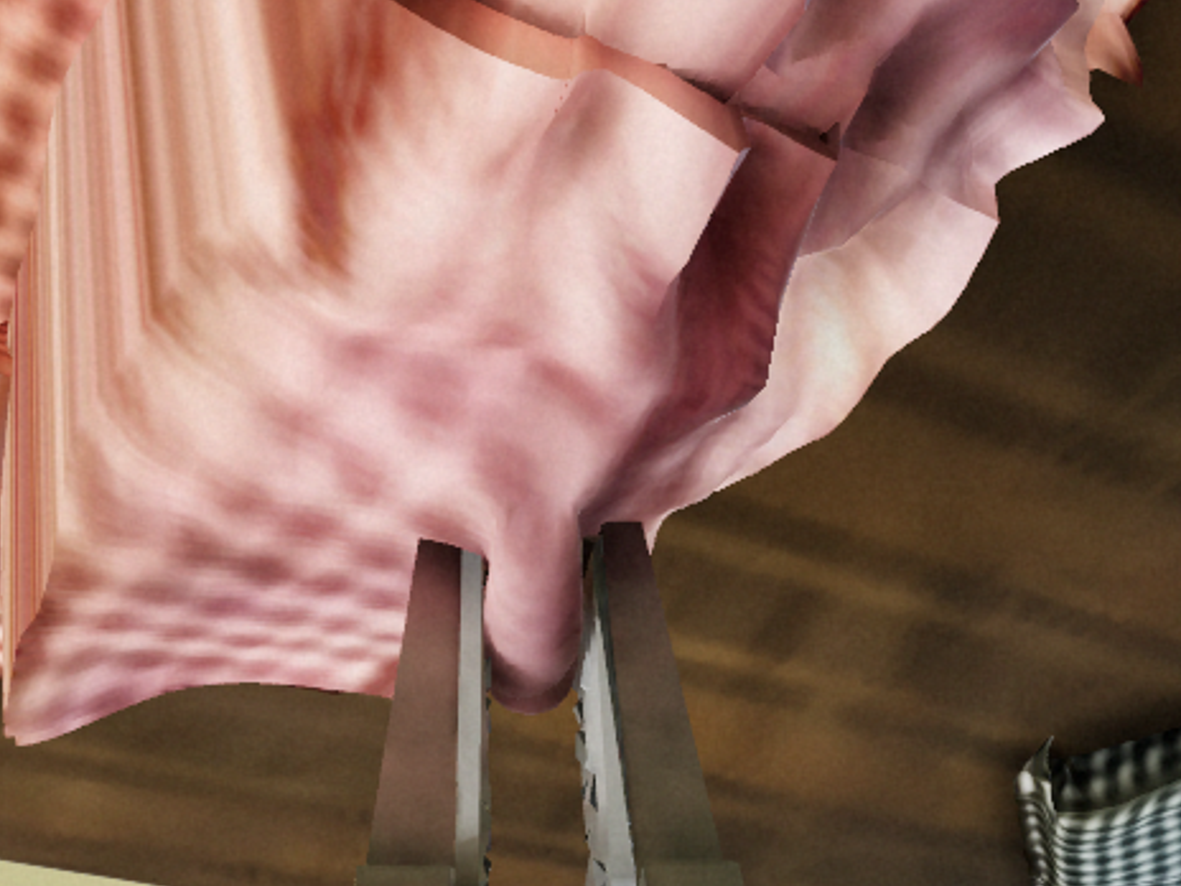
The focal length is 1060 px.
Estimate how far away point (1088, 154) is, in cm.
22.3
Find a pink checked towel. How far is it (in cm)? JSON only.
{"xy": [250, 362], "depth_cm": 9.9}
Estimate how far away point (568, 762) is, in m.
0.376
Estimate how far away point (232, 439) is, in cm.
10.3
